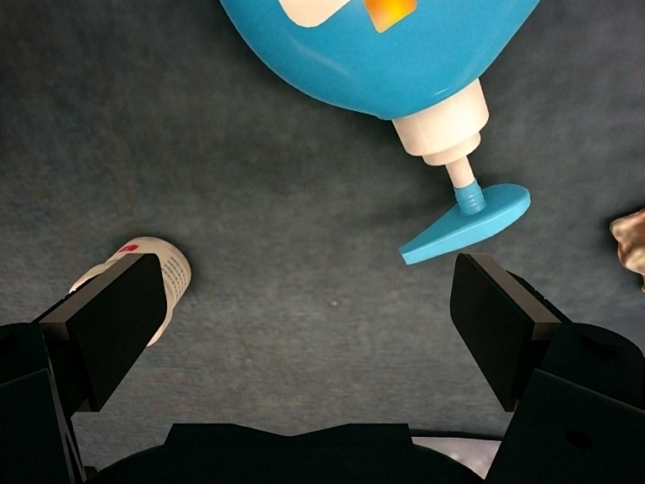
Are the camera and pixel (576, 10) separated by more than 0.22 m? No
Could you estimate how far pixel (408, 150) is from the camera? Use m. 0.153 m
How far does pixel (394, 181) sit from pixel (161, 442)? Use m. 0.339 m
